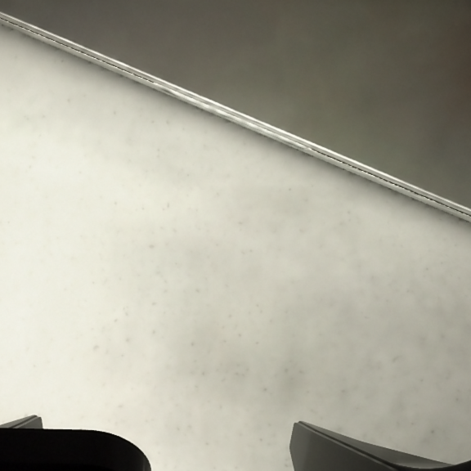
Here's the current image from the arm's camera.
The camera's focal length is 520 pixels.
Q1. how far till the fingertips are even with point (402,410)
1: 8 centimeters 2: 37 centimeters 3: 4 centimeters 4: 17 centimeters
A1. 1

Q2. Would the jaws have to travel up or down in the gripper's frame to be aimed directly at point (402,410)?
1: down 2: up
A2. 1

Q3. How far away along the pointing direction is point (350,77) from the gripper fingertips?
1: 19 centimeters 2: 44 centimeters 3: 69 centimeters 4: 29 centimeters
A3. 1

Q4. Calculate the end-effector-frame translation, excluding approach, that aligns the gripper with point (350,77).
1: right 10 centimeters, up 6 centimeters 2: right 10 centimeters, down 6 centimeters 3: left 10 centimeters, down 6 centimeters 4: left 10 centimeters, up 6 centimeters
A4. 1

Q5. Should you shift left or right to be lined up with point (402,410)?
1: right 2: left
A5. 1

